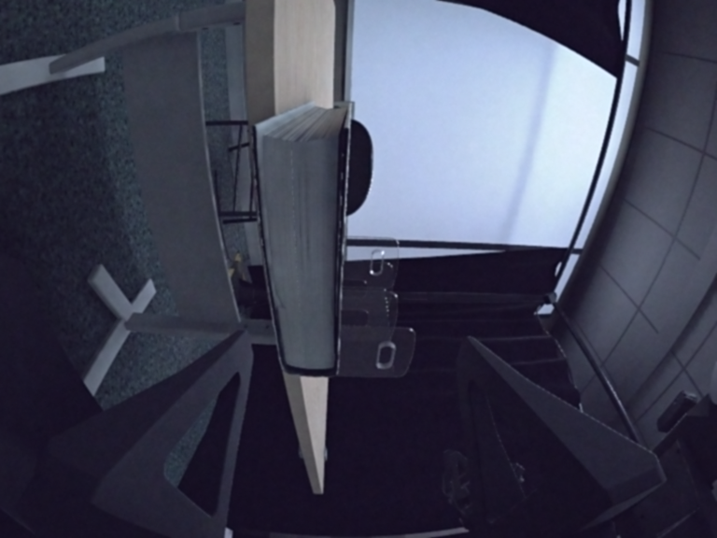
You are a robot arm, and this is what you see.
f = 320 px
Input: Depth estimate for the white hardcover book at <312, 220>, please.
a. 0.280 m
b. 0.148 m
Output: b.
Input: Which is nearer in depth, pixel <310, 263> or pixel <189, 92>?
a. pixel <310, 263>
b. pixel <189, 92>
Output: a.
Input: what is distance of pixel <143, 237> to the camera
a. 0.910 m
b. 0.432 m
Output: a.
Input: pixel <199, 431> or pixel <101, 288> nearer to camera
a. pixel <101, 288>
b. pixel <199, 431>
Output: a.
